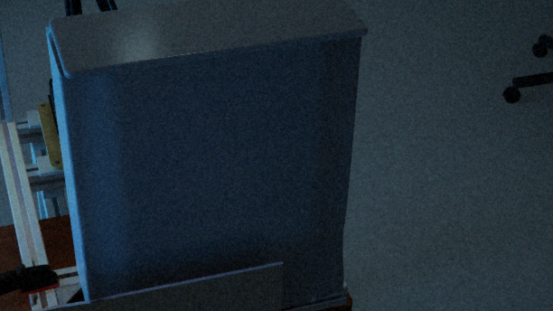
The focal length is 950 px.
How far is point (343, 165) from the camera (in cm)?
131.1
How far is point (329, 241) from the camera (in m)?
1.39
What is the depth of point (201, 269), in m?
1.33
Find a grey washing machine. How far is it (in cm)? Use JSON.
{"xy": [228, 129], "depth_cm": 121.0}
